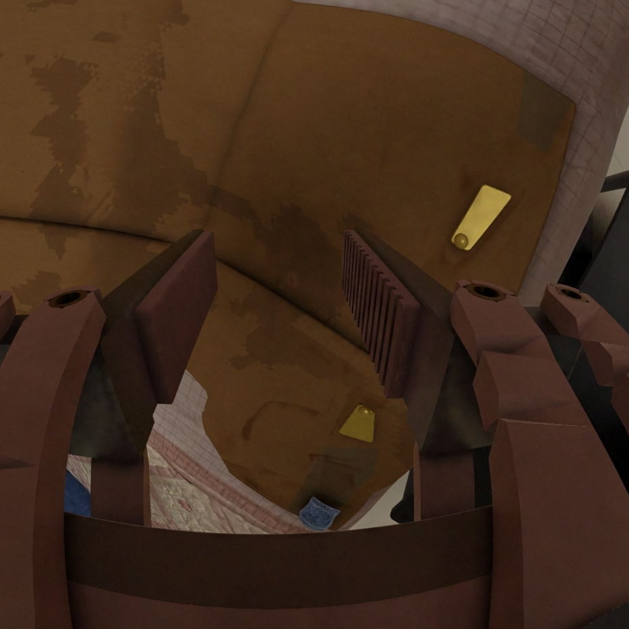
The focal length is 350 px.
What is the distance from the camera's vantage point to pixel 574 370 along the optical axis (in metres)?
0.30

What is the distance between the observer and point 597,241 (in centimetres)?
50.6

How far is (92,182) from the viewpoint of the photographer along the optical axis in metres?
0.21

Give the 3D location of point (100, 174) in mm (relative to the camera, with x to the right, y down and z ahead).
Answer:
(-163, -108, 215)

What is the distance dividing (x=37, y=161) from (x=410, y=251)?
0.28 meters

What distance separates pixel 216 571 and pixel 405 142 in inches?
8.79

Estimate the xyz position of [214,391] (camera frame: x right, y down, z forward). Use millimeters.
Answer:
(-97, 74, 318)

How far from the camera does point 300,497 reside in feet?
1.03

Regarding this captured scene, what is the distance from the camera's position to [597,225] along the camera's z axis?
49.9 centimetres

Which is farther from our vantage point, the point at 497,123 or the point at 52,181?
the point at 52,181

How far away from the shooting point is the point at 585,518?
0.044 ft

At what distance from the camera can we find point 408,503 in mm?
415

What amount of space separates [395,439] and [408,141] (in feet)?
0.71

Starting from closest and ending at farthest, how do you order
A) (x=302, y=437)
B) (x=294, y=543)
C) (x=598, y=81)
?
(x=294, y=543)
(x=598, y=81)
(x=302, y=437)

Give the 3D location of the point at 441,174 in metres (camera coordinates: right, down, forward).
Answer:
(0.079, -0.087, 0.194)

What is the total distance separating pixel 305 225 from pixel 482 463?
34.6cm

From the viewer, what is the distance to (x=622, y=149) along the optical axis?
0.43 metres

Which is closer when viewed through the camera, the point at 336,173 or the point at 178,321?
the point at 178,321

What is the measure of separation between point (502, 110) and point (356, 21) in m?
0.12

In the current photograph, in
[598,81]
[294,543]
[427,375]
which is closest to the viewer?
[294,543]

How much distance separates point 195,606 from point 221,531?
1.616 ft

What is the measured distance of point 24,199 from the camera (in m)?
0.19

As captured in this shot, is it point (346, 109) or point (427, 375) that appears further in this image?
point (346, 109)
